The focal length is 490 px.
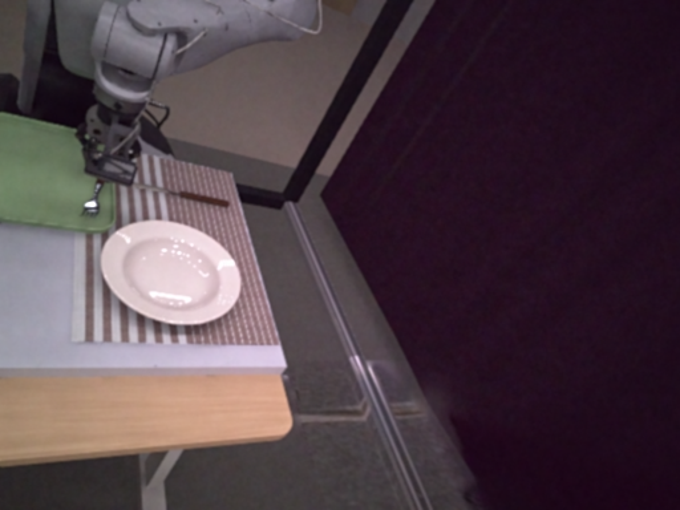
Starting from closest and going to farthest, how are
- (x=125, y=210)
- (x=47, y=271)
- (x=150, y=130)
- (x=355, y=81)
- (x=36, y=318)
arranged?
(x=36, y=318)
(x=47, y=271)
(x=125, y=210)
(x=150, y=130)
(x=355, y=81)

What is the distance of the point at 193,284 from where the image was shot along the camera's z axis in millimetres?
802

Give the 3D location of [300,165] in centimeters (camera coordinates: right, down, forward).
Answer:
(-16.6, -38.0, 208.9)

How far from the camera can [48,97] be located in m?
1.161

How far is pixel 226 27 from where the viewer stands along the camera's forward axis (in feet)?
2.494

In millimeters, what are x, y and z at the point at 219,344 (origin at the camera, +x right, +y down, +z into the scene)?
(-186, 138, 762)

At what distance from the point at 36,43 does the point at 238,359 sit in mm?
676

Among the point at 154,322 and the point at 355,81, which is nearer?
the point at 154,322

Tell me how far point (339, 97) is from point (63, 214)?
1.307m

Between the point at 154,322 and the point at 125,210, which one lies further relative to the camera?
the point at 125,210

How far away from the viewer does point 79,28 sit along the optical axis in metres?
0.814

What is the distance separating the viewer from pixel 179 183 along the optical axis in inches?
38.71

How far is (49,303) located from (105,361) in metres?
0.116

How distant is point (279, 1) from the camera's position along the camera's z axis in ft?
2.749

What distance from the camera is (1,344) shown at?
60.5 centimetres

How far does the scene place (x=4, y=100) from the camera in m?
1.280

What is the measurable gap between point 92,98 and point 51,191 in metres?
0.497
